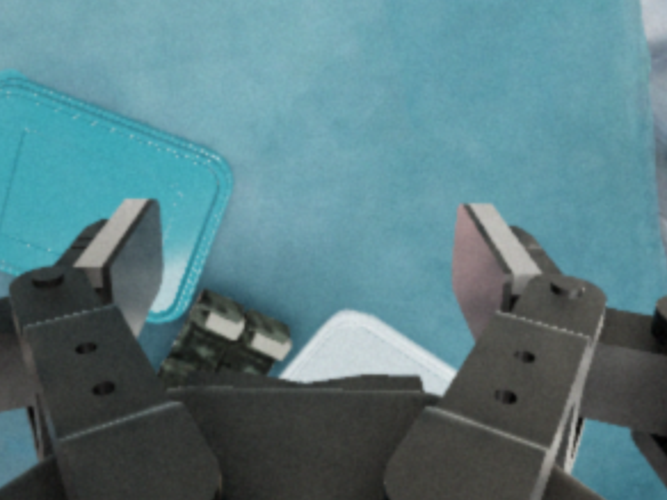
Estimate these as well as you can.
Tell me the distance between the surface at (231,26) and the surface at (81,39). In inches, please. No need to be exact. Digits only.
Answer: 3
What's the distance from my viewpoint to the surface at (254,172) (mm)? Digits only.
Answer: 363
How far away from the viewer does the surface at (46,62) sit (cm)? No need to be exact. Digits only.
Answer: 33
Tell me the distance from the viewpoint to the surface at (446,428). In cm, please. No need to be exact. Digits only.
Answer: 7
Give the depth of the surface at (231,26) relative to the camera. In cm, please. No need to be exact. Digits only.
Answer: 33
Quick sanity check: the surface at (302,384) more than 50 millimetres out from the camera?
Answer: Yes
